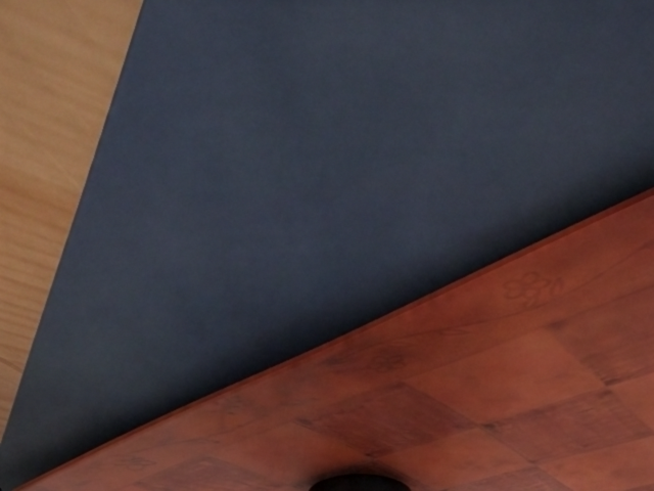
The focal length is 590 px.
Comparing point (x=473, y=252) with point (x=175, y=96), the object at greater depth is point (x=473, y=252).
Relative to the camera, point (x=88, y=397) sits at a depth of 132 mm.
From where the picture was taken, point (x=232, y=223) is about 90 mm away.
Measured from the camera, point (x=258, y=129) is 77 mm away.
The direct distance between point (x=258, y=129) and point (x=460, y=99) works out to 26 mm.
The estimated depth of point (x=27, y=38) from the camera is 70 mm.
